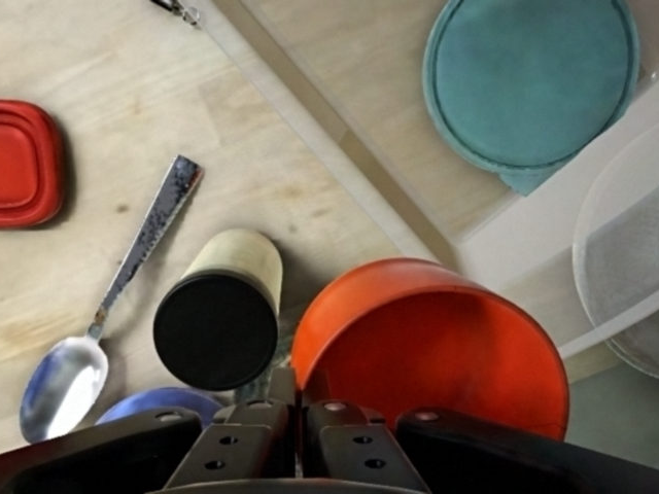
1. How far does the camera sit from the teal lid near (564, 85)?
11.6 in
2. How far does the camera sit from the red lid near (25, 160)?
11.4 in
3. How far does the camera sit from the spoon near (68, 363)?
12.6 in
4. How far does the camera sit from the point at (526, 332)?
6.2 in
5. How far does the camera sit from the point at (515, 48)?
11.4 in
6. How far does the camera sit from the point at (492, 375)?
7.5 in
